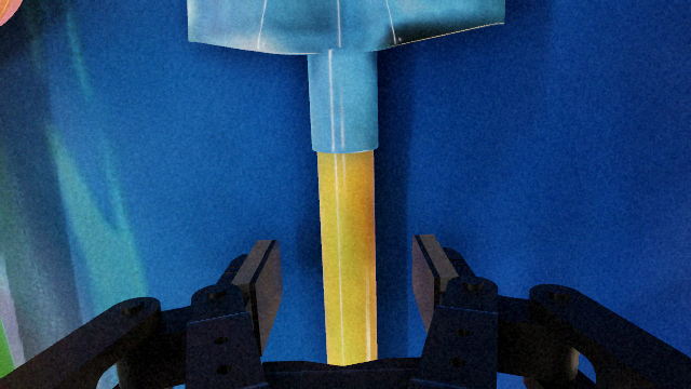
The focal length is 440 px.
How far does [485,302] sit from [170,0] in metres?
0.13

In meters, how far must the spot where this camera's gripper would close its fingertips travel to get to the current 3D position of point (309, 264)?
0.02

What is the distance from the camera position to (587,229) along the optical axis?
17.1cm

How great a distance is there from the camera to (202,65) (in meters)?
0.15

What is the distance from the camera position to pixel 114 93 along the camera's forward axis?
15.2 cm

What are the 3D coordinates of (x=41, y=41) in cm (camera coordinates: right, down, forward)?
(-10.1, -5.1, 14.7)

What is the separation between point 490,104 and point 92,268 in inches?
6.26

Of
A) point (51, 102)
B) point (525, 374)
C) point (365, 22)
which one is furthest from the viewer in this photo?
point (51, 102)

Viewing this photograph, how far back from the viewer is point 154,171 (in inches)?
6.26

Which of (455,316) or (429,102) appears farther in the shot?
(429,102)

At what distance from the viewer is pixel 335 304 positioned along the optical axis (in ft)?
0.51

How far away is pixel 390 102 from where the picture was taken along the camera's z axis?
0.16 metres

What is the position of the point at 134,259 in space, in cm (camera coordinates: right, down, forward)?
(-7.9, 2.5, 16.7)

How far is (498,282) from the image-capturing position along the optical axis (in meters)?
0.17

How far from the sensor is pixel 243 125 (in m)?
0.16

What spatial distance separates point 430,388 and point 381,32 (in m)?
0.09

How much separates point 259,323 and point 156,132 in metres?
0.08

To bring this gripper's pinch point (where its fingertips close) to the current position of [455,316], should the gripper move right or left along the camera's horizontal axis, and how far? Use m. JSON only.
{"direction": "right", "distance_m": 0.021}

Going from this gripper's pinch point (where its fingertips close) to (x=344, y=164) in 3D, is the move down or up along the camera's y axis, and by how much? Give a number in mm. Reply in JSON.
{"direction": "up", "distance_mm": 35}

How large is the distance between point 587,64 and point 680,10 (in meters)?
0.04

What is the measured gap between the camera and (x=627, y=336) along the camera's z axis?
3.37 inches

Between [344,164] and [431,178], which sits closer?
[344,164]

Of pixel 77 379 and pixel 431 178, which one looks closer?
pixel 77 379

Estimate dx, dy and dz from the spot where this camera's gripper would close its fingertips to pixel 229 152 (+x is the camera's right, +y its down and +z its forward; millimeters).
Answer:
(-42, -40, 8)

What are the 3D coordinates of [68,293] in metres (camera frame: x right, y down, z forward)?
(-0.106, 0.038, 0.169)

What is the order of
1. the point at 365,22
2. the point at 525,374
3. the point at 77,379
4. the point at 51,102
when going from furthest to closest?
the point at 51,102 > the point at 365,22 > the point at 525,374 > the point at 77,379
